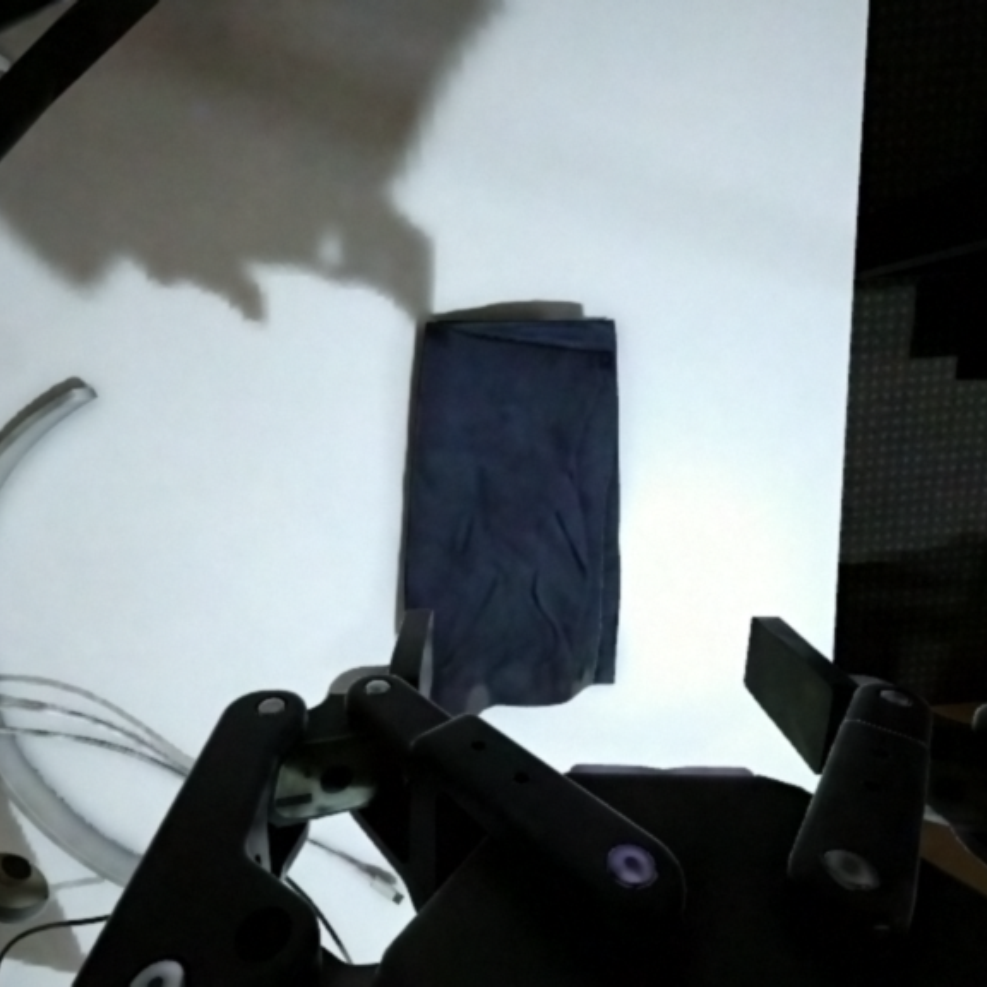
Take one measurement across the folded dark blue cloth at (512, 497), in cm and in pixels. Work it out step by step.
Physical span ≈ 24.3 cm
Edges: (512, 320), (512, 705)
Span in the image = 705 − 320 = 385 px
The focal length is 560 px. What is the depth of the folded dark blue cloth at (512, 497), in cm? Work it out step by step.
Distance from the camera = focal length × physical span ÷ span in the image = 560 × 24.3 ÷ 385 = 35.3 cm
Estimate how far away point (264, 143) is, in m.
0.340
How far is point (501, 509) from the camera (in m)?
0.357
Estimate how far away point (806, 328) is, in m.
0.369
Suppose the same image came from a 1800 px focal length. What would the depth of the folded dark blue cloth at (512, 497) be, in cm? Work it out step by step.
Distance from the camera = focal length × physical span ÷ span in the image = 1800 × 24.3 ÷ 385 = 113.6 cm
